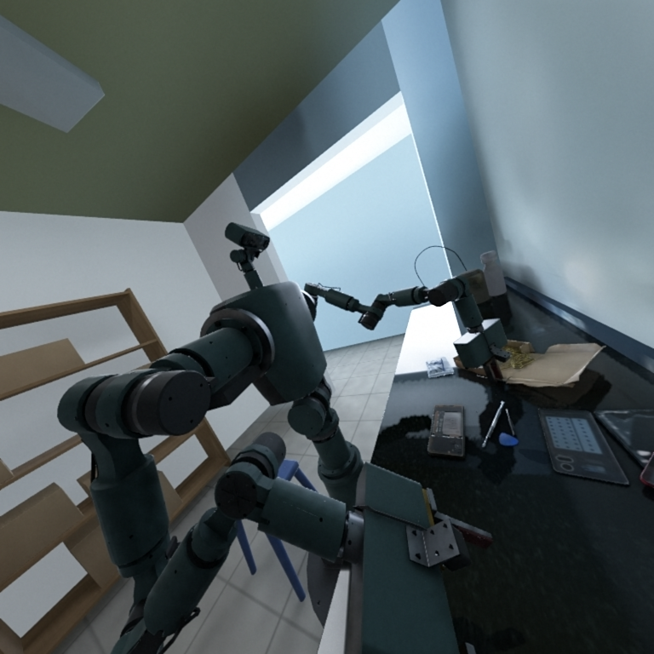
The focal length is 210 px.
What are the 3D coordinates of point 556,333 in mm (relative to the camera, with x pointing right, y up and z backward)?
(751, -21, -693)

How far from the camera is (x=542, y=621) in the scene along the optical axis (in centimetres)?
23.6

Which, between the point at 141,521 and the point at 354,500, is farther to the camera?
the point at 354,500

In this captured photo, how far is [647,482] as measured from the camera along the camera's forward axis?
0.957 feet

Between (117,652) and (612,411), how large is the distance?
0.841m

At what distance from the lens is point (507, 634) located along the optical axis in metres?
0.236

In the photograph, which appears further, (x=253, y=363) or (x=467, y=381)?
(x=467, y=381)

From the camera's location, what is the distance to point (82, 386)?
0.260 metres

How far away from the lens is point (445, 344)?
0.913m

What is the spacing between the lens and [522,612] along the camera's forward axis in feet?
0.805

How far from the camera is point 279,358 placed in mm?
496

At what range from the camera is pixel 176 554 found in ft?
0.833

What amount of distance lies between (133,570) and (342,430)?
5.821 feet

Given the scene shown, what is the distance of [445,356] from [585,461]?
0.487 meters

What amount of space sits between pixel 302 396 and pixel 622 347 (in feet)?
2.589

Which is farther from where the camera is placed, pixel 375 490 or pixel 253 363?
pixel 253 363

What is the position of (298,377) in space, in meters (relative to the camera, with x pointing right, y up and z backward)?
(-0.071, -0.127, -0.530)
